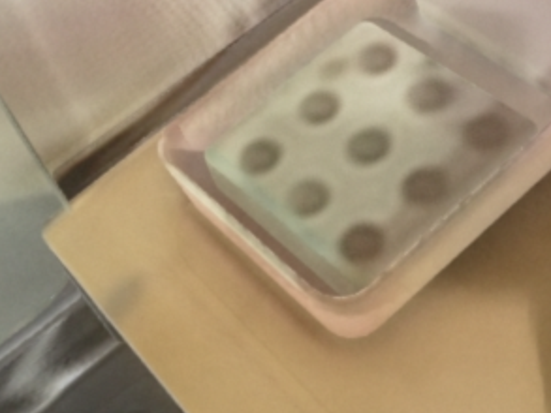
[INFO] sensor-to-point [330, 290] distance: 0.34 meters
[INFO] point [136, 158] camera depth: 0.39 meters
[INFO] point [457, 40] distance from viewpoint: 0.40 meters
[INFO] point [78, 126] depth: 0.39 meters
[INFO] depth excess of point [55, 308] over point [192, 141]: 0.09 meters
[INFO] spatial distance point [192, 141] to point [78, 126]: 0.06 meters
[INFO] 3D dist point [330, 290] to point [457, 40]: 0.12 meters
